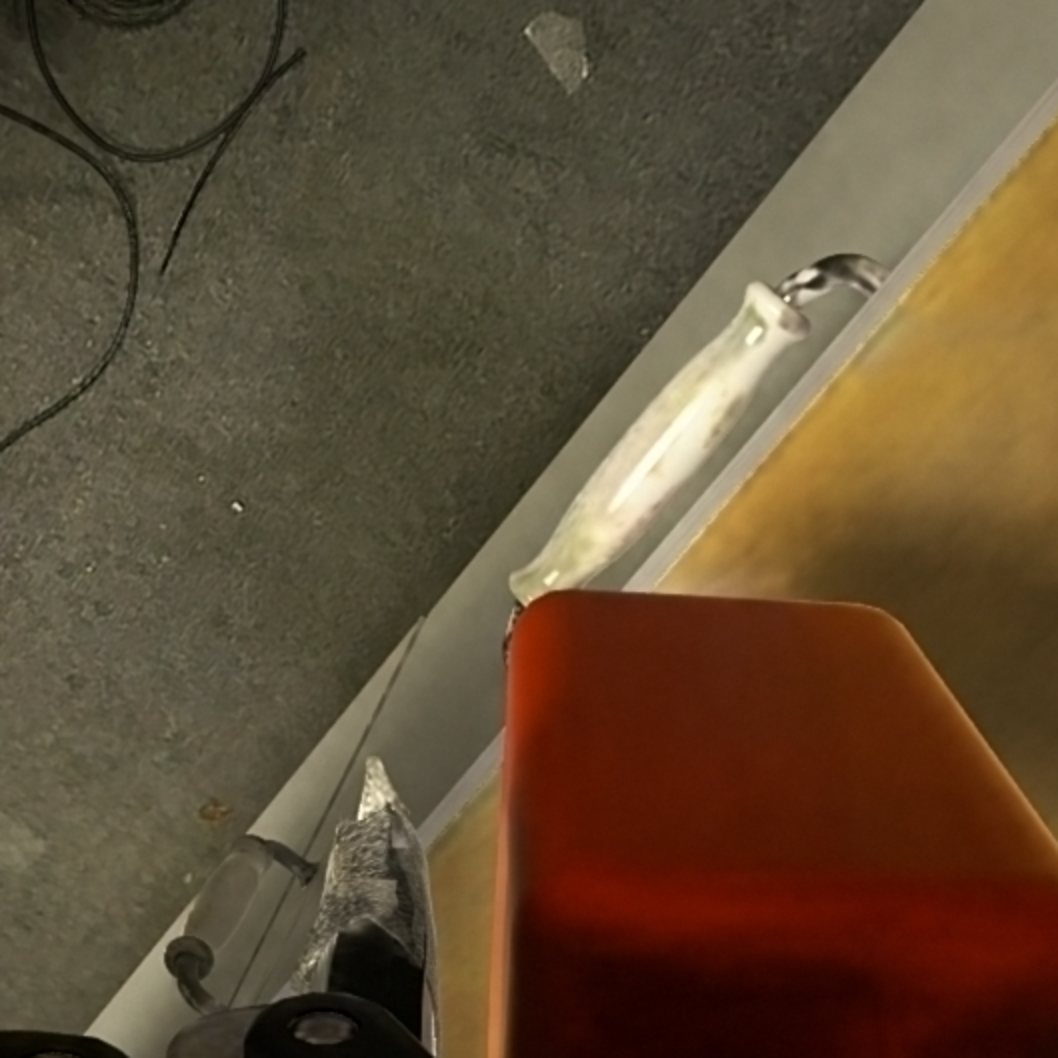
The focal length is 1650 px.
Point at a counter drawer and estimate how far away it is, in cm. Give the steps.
Location: (639, 461)
Endpoints: (516, 595), (845, 254)
Size in the image = sqrt((845 - 516)^2 + (595 - 254)^2) = 474 px
True size ≈ 11.5 cm
Distance = focal length * true size / size in the image = 1650 * 11.5 / 474 = 40.0 cm
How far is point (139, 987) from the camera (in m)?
1.150
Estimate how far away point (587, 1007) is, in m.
0.146
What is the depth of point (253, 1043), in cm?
11.6
